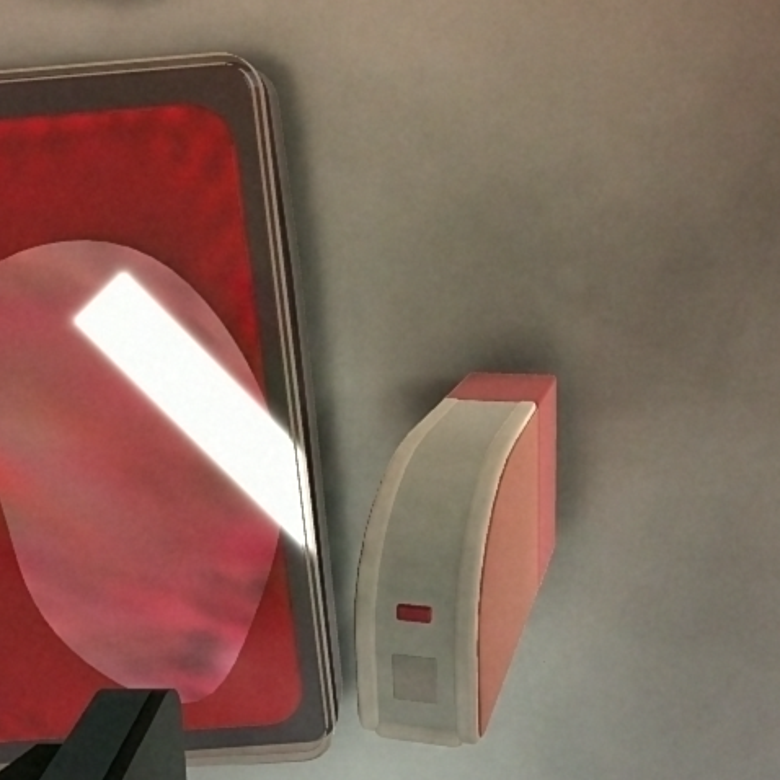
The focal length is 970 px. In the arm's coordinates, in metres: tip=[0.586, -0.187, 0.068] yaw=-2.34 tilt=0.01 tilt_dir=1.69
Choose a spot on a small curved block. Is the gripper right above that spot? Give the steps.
Small curved block: pixel (465, 620)
Where the gripper would land: (497, 622)
Offset right in the image ≈ -0.004 m
Offset up in the image ≈ 0.006 m
Image right, in the arm's axes = (cos(yaw), sin(yaw)) = (cos(-2.34), sin(-2.34)) = (-0.696, -0.718)
Image up, in the arm's axes = (-sin(yaw), cos(yaw)) = (0.718, -0.696)
Move = offset right × image right + offset up × image up = -0.004 × (-0.696, -0.718) + 0.006 × (0.718, -0.696) = (0.007, -0.001) m
Goal = tip + move = (0.586, -0.187) + (0.007, -0.001) = (0.593, -0.188) m
Length of the move = √(0.007² + (-0.001)²) = 0.007 m
Lined up (within 0.02 m)? 0.007 < 0.02, so yes
